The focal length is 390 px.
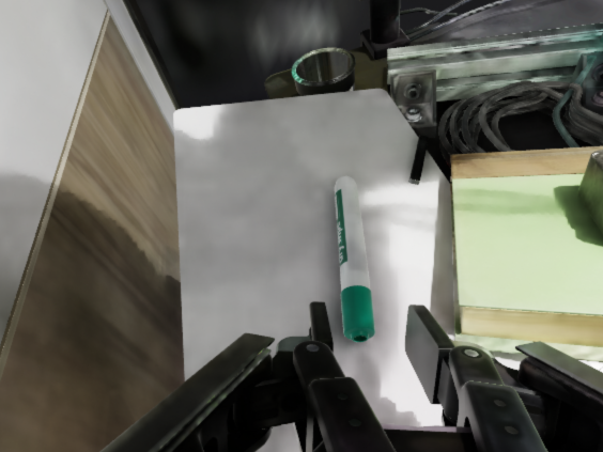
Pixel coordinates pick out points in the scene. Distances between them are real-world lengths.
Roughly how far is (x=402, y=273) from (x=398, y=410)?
0.268ft

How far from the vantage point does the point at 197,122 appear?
0.34m

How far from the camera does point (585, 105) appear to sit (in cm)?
34.4

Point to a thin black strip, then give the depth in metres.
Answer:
(417,170), 0.298 metres

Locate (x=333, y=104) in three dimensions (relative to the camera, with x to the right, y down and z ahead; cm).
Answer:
(2.8, -11.1, 36.2)

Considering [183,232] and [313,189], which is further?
[313,189]

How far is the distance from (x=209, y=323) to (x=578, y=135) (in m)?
0.34

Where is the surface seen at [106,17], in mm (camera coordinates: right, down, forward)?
(-345, -367, 686)

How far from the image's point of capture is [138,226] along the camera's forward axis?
0.60m

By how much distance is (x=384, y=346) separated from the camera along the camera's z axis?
8.30 inches

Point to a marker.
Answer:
[360, 277]

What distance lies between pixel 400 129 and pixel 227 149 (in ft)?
0.48

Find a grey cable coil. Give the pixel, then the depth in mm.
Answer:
(581, 118), 336 mm

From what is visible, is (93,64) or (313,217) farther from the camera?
(93,64)

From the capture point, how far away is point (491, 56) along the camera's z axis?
1.170ft

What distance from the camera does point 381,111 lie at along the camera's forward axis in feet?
1.17

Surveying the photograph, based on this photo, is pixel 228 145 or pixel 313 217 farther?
pixel 228 145

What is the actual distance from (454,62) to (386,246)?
208 millimetres

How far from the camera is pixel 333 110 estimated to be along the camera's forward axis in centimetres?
35.5

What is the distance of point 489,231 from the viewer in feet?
0.74
